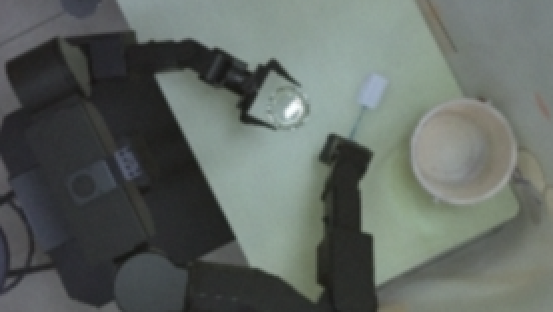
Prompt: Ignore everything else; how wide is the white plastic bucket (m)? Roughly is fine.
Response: 0.2 m, roughly.

